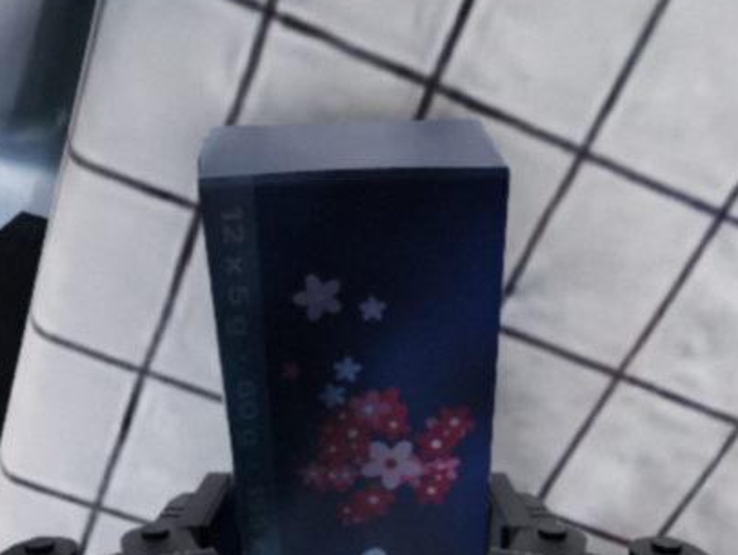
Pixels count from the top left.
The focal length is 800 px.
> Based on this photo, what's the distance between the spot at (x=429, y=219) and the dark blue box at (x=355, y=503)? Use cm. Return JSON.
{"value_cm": 6.1}
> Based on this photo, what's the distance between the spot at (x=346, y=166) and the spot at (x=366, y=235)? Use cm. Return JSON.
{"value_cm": 1.2}
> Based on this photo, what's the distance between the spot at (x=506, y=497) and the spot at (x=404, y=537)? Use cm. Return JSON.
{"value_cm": 2.3}
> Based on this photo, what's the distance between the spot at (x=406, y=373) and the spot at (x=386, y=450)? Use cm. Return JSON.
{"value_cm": 1.7}
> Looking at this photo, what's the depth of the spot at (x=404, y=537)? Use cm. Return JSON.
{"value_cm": 16.1}
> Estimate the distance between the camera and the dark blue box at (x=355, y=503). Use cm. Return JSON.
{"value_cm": 15.7}
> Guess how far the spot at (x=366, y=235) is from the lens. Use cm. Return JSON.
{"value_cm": 13.5}
